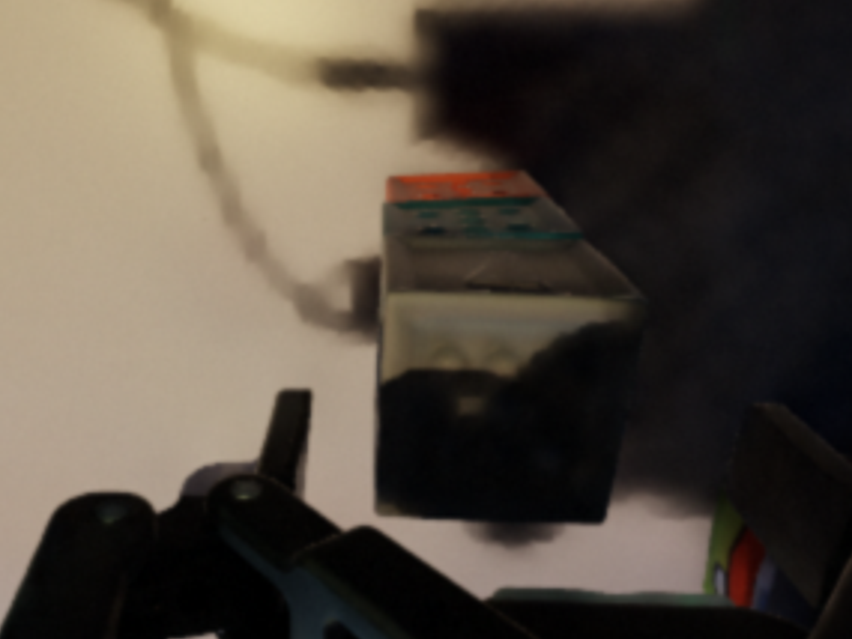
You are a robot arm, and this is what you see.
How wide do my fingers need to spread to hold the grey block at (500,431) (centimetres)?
5.4 centimeters
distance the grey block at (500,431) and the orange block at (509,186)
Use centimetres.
14.2 centimeters
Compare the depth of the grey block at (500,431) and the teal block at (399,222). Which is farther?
The teal block
